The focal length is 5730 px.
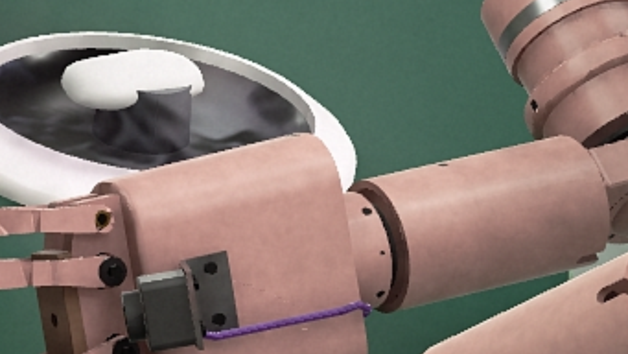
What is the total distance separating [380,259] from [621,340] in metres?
0.343

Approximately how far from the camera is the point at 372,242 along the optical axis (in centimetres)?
200.7

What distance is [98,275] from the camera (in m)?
1.961

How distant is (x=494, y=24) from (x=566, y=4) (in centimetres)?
3.3

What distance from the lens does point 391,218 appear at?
202.0cm

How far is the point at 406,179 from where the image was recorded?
6.646 ft

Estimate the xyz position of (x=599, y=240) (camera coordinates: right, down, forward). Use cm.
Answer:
(10.2, 2.3, 205.3)

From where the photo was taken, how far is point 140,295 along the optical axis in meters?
1.935

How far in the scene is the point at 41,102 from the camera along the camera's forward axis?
7.689ft

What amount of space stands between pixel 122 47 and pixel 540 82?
13.33 inches

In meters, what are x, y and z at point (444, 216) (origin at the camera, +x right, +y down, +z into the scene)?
(0.046, 0.014, 2.018)

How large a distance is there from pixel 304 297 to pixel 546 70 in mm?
154

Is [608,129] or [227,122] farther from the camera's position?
[227,122]

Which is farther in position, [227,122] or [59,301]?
[227,122]

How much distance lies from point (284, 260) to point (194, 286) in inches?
2.37

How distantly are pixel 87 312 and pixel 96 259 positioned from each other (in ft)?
0.062

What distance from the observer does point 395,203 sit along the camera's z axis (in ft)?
6.607

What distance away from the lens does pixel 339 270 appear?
1999 millimetres

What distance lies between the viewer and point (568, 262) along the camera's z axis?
205.3 centimetres

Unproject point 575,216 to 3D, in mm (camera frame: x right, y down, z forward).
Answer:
(93, 14, 2043)

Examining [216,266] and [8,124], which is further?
[8,124]
